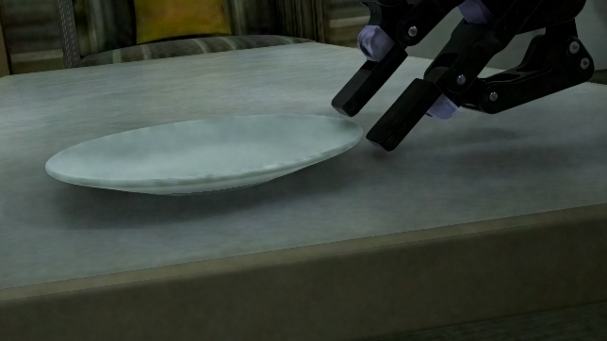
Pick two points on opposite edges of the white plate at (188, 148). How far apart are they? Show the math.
True size ≈ 12.7 cm
Edges: (49, 174), (361, 138)
Size in the image = √((361 − 49)² + (174 − 138)²) = 314 px
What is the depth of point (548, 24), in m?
0.327
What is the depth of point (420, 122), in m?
0.402
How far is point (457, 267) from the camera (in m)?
0.219
